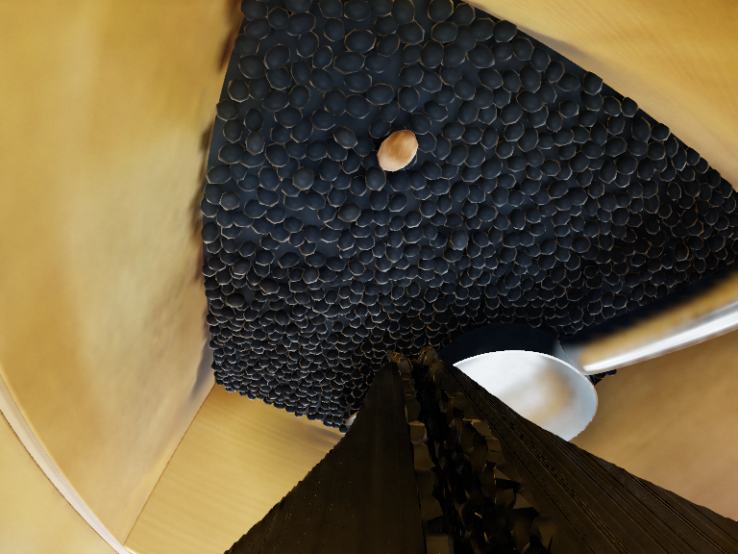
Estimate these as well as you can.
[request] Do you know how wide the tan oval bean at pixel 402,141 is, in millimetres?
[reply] about 11 mm
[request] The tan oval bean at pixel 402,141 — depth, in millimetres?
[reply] about 116 mm
